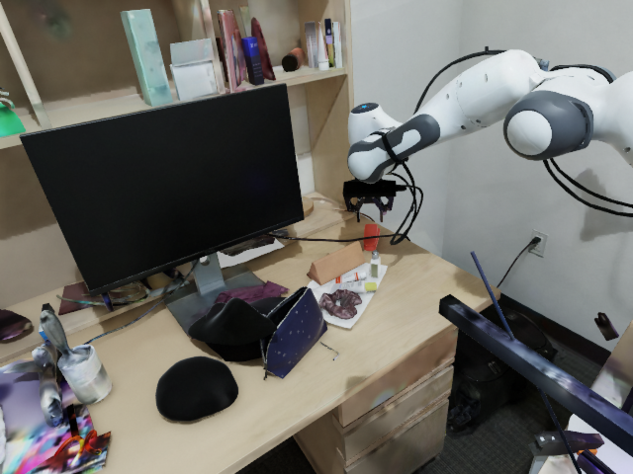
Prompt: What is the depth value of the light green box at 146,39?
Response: 89.7cm.

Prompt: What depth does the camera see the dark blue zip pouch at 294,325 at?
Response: 85.8cm.

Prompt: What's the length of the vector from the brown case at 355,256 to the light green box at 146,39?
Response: 73.2cm.

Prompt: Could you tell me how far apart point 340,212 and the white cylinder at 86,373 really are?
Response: 90.2cm.

